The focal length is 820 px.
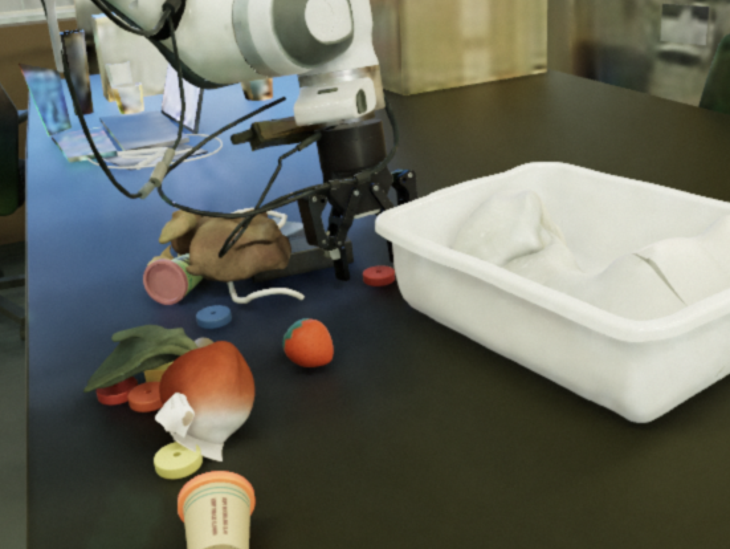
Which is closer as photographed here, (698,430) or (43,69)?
(698,430)

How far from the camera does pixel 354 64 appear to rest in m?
0.836

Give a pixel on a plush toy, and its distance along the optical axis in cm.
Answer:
(194,390), 65.7 cm

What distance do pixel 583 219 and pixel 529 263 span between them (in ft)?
0.451

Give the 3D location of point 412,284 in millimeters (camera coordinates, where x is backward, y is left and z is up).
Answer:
(-826, -48, -10)

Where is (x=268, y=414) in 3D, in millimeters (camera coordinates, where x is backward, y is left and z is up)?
(-713, 84, -121)

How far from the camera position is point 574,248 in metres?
0.953

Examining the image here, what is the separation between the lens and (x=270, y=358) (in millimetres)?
802

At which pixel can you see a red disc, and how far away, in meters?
(374,275), 0.937 meters

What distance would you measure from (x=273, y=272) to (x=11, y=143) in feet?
4.708

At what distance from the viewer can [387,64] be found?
6.247 ft

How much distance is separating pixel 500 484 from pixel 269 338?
12.70 inches

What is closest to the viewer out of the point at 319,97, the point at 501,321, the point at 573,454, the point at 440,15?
the point at 573,454

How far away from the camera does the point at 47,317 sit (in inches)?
36.68

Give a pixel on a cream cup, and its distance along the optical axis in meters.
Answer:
[221, 517], 0.532 meters

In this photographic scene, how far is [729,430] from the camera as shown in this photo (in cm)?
63.6

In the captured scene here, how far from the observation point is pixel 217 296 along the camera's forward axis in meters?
0.946

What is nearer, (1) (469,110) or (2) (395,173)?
(2) (395,173)

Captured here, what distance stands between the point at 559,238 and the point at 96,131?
116.7 centimetres

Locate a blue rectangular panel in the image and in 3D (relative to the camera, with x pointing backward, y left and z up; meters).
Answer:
(48, 86), at (-1.736, 0.665, 0.394)

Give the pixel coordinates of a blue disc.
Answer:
[220,314]

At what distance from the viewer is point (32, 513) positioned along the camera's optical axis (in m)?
0.617
